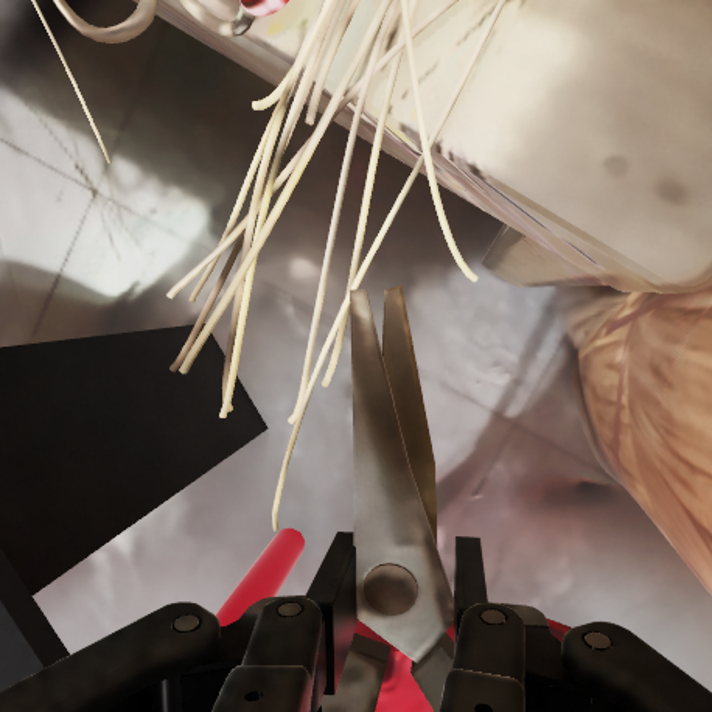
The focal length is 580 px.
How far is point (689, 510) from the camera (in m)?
0.33
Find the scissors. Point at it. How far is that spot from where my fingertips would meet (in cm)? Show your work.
Where the fingertips would meet: pixel (408, 568), depth ≈ 15.7 cm
Scissors: pixel (406, 602), depth ≈ 14.6 cm
Forward = object depth - fingertip depth = 14.6 - 15.7 = -1.1 cm
Right of the fingertips ≈ 0.0 cm
Down from the fingertips ≈ 0.5 cm
Total distance = √(forward² + right² + down²) = √((-1.1)² + 0.0² + 0.5²) = 1.2 cm
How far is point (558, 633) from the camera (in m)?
0.49
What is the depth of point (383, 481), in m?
0.14
